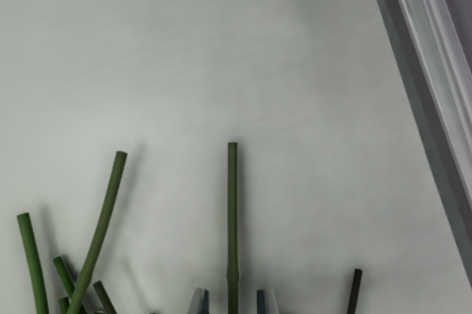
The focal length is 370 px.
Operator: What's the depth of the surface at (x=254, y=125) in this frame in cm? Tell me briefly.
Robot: The surface at (x=254, y=125) sits about 18.5 centimetres away.
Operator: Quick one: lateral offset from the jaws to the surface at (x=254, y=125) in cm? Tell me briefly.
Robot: From here, 1.0 centimetres to the right.
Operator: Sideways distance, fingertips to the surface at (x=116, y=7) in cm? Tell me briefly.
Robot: Just about 5.8 centimetres to the left.
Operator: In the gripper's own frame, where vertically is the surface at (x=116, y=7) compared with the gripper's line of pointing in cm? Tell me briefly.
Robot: Looks like 14.0 centimetres up.
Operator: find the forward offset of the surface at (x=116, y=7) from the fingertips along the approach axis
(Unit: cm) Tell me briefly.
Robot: About 3.5 centimetres along the axis.
